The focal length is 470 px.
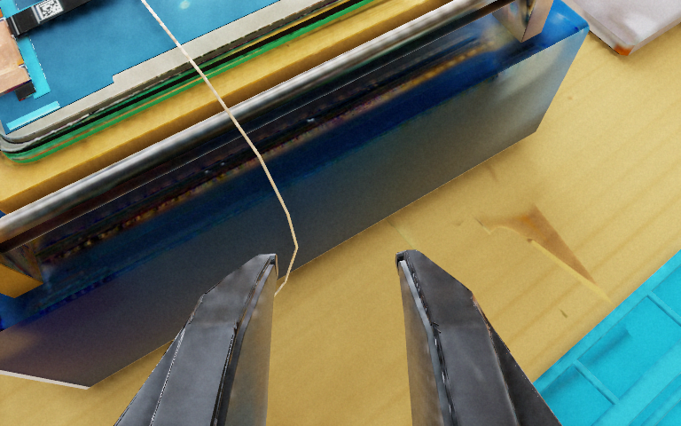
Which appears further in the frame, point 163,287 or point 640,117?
point 640,117

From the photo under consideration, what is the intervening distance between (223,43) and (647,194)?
0.23 meters

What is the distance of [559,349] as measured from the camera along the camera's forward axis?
0.728 feet

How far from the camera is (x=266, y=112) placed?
0.499ft

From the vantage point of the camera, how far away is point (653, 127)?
27.3 cm

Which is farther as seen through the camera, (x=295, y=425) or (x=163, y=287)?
(x=295, y=425)

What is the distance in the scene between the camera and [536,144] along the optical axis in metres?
0.27

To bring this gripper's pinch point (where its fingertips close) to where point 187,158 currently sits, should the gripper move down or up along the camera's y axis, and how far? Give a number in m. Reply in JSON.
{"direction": "up", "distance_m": 0.026}

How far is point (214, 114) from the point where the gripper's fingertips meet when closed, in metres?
0.09

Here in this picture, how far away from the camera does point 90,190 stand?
14.0cm

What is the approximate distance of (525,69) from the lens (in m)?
0.19

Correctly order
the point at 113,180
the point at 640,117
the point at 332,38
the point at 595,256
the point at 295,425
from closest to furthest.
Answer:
the point at 113,180
the point at 332,38
the point at 295,425
the point at 595,256
the point at 640,117

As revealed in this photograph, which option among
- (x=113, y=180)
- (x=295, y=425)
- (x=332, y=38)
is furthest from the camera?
(x=295, y=425)

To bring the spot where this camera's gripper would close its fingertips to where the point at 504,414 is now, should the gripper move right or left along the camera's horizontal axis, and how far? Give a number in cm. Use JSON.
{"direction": "right", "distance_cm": 1.7}

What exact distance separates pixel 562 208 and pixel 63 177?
23.1 cm

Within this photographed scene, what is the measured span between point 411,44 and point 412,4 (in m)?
0.02

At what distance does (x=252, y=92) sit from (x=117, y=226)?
64 mm

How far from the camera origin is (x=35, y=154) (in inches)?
5.62

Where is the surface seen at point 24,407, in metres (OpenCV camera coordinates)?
(-0.146, 0.090, 0.218)

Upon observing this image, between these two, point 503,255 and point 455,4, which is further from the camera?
point 503,255

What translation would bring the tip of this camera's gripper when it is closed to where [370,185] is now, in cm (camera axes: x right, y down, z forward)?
(1.3, -2.0, 11.3)

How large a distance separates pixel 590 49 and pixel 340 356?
24.5 cm

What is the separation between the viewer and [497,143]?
24.2 centimetres

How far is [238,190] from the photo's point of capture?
6.50 inches

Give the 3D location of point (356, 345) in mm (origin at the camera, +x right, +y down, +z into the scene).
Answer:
(8, 63, 226)

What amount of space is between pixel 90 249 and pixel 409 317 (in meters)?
0.12

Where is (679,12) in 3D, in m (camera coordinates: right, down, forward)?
(0.209, -0.123, 0.291)
